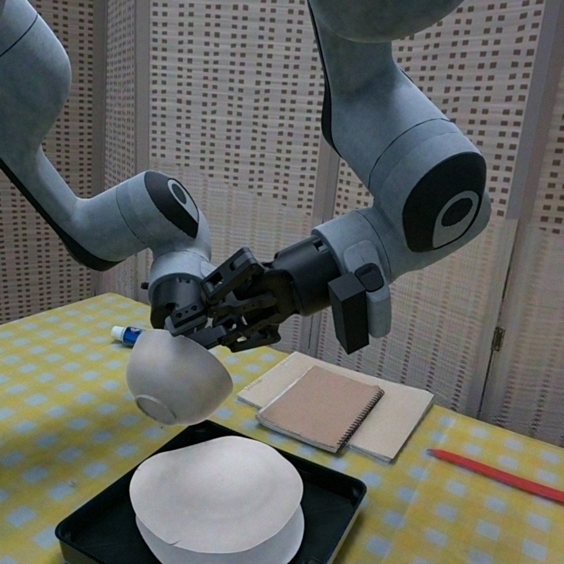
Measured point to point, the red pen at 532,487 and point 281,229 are 0.80 meters apart.
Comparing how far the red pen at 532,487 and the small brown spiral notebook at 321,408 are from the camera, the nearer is the red pen.
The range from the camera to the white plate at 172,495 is 0.58 meters.
